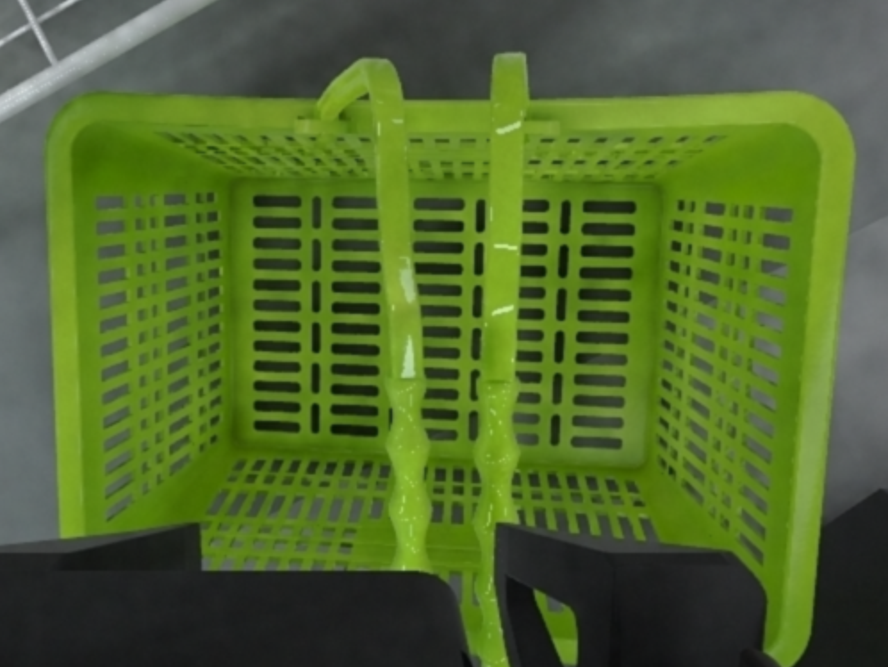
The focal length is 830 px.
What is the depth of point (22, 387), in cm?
59.4
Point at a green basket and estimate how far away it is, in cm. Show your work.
Location: (88, 143)
Opposite edges: (51, 327), (830, 400)
Span in the image = √((830 - 51)² + (400 - 327)²) = 782 px
Real span ≈ 34.4 cm
Depth = focal length × real span / span in the image = 830 × 34.4 / 782 = 36.5 cm
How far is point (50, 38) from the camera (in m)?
0.555
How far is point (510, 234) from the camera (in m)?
0.218
